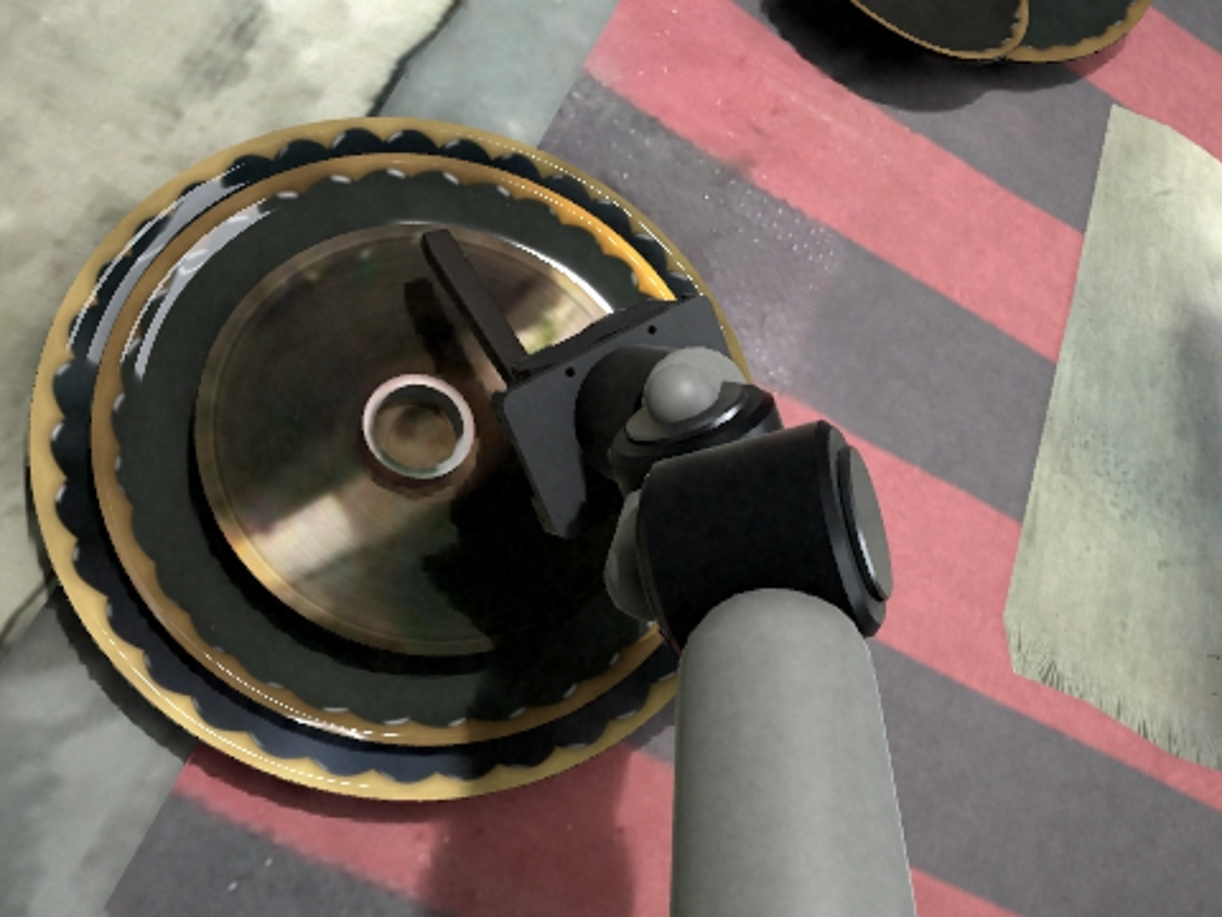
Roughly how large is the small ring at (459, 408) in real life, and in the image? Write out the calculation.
Real span ≈ 5.4 cm
Edge pixels: (374, 472), (455, 391)
Span in pixels = √((455 - 374)² + (472 - 391)²) = 115 px
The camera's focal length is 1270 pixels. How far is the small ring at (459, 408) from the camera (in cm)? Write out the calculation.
Distance from the camera = focal length × real span / span in pixels = 1270 × 5.4 / 115 = 59.6 cm
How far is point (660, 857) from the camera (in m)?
0.632
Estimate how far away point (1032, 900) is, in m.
0.708
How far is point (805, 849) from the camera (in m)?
0.285
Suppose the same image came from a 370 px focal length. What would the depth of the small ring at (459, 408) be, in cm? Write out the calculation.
Distance from the camera = focal length × real span / span in pixels = 370 × 5.4 / 115 = 17.4 cm
